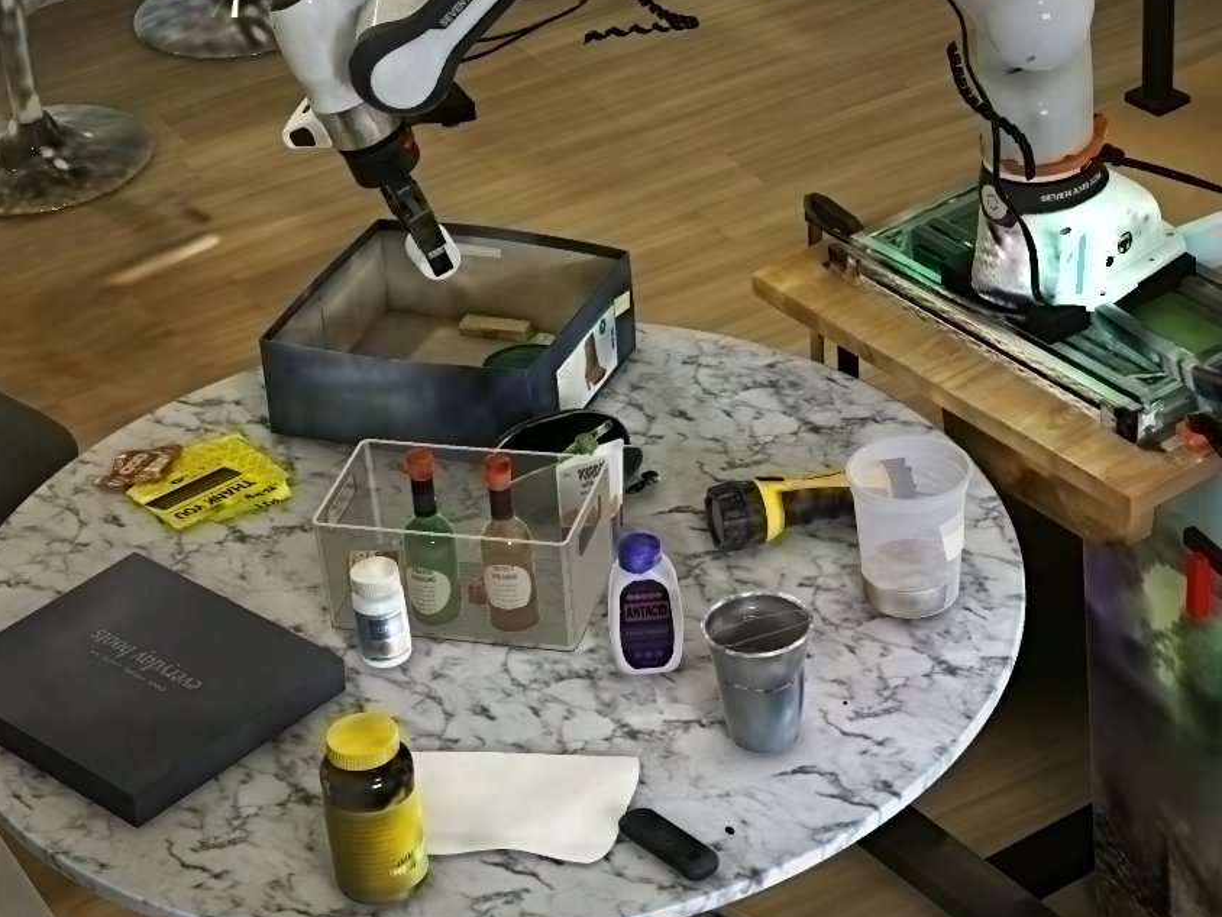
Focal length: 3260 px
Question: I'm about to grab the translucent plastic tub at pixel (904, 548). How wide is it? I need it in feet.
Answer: 0.3

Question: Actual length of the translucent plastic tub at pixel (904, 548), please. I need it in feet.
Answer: 0.6

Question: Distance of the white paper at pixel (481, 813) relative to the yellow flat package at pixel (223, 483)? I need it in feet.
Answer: 2.1

